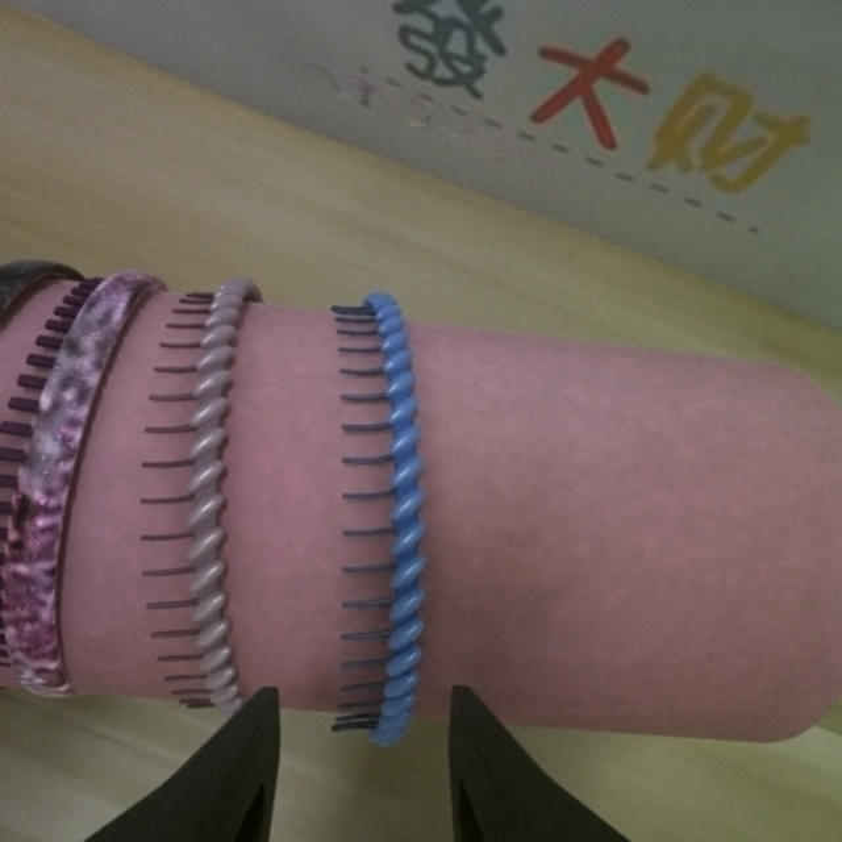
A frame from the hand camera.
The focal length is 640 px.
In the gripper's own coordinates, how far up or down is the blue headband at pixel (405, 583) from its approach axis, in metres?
0.011 m up.
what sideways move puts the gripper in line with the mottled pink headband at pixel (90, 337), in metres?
0.061 m left.
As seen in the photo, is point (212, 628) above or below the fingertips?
Above.
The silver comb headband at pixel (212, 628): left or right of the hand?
Left.
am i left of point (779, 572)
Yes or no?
Yes.
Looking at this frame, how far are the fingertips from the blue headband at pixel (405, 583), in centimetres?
2.8 cm.
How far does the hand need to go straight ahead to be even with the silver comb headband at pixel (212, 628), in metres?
0.028 m.
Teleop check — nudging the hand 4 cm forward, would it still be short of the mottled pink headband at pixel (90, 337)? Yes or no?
Yes.
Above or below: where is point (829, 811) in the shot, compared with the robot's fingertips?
Below.
